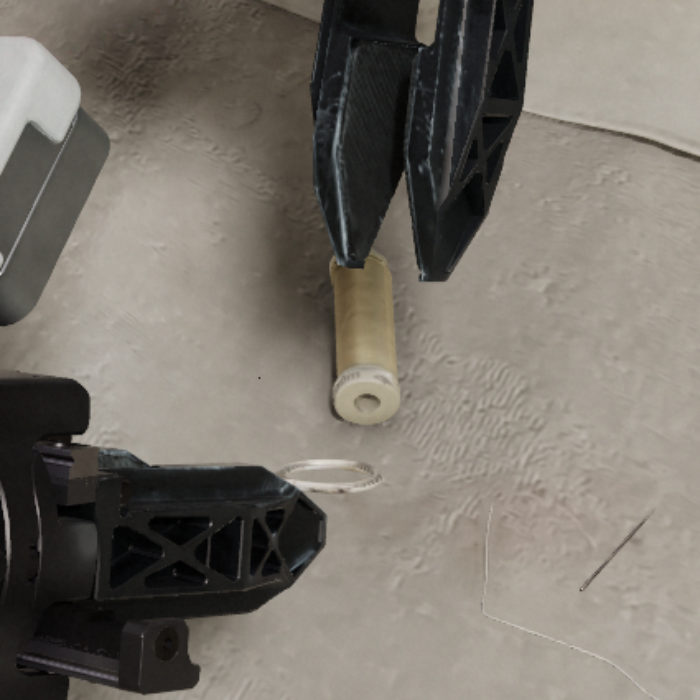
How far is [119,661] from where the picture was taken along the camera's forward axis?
479 mm

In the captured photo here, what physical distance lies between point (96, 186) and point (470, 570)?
17.0 centimetres

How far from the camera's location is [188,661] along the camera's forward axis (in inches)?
19.02

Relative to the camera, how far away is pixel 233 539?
526mm

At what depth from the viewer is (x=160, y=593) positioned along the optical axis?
508mm

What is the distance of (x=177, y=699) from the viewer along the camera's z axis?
691 millimetres

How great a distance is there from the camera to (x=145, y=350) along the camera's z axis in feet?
2.55

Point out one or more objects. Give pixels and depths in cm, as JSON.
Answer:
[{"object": "pale yellow thread spool", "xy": [356, 384], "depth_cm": 75.6}]

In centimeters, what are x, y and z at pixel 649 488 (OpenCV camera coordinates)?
(8.0, 3.7, 75.8)

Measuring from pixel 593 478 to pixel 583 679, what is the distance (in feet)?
0.23

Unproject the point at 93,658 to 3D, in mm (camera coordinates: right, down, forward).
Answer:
(-44, 53, 483)

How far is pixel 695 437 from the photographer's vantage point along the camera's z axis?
2.533 feet

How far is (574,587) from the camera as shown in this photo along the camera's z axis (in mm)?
728
